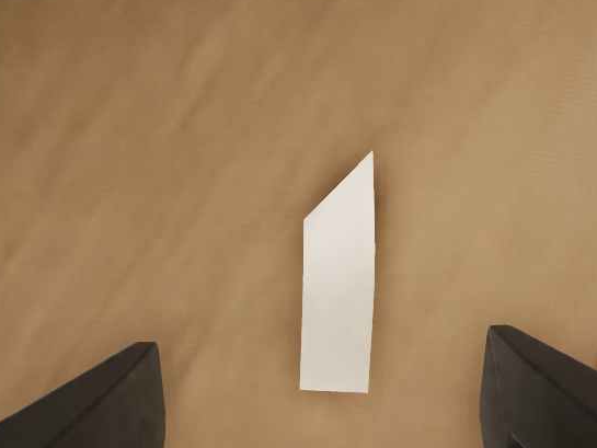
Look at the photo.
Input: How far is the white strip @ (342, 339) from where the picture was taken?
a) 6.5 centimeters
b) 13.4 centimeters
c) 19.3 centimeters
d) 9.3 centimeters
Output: b) 13.4 centimeters
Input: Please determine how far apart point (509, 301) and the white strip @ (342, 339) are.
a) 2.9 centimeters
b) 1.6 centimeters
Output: a) 2.9 centimeters
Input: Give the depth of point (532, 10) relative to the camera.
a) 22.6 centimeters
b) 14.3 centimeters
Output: b) 14.3 centimeters
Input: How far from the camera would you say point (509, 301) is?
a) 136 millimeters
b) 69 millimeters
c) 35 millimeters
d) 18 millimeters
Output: a) 136 millimeters
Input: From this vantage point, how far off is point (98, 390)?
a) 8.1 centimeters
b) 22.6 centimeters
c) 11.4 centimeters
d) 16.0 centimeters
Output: a) 8.1 centimeters
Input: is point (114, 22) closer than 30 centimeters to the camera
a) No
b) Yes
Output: b) Yes
